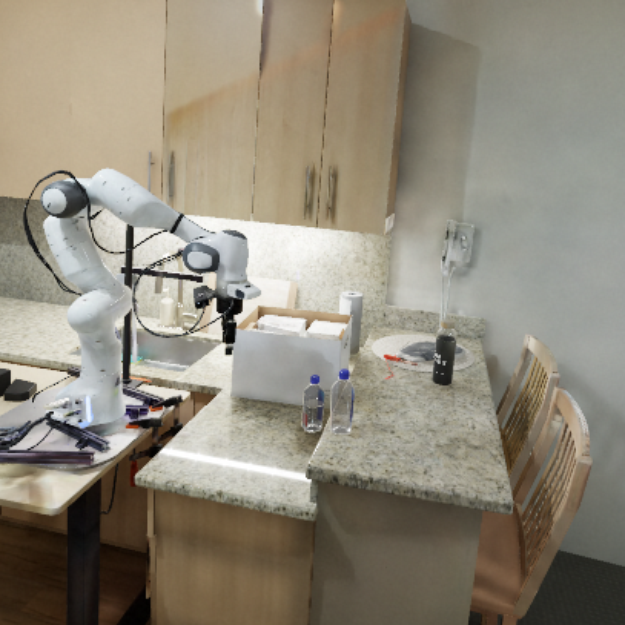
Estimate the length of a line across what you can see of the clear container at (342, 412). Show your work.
Physical size ≈ 15.5 cm
Endpoints: (342, 379), (342, 434)
Size in pixels = 434 - 379 = 55 px
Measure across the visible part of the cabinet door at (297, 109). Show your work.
Physical size ≈ 28.2 cm
Endpoints: (258, 107), (325, 112)
Size in pixels = √((325 - 258)² + (112 - 107)²) = 67 px
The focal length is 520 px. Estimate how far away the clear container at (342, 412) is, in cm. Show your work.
Depth = focal length · physical size / size in pixels = 520 · 15.5 / 55 = 146.5 cm
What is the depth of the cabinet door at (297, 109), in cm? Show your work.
Depth = focal length · physical size / size in pixels = 520 · 28.2 / 67 = 218.9 cm
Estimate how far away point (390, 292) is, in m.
2.457
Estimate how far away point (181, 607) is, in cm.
148.2
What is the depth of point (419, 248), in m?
2.401
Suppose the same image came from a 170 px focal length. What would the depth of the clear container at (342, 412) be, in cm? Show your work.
Depth = focal length · physical size / size in pixels = 170 · 15.5 / 55 = 47.9 cm
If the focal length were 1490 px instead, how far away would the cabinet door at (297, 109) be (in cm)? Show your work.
Depth = focal length · physical size / size in pixels = 1490 · 28.2 / 67 = 627.1 cm
